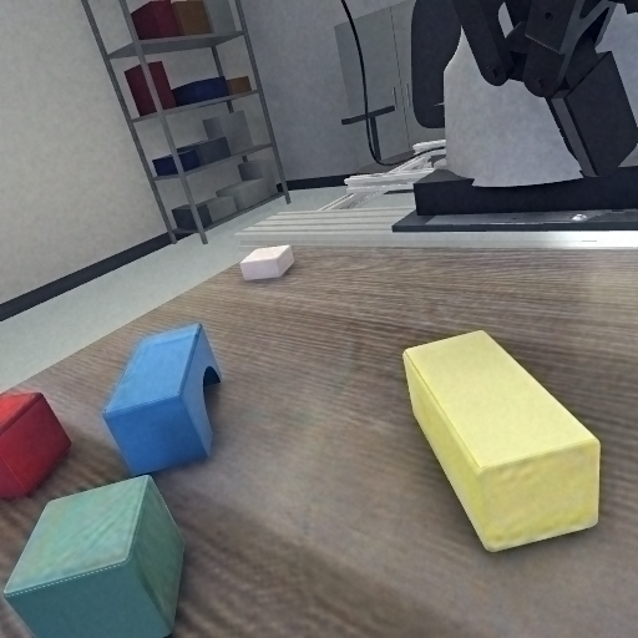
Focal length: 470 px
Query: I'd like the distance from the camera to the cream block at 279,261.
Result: About 34.2 cm.
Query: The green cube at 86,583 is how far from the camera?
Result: About 10.8 cm.
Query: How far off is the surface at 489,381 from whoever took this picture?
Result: About 13.5 cm.
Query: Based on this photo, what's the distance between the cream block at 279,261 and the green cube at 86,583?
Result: About 25.6 cm.
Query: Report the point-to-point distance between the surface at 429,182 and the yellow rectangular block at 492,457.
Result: About 30.2 cm.
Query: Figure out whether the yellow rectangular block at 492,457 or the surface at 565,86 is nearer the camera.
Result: The yellow rectangular block at 492,457.
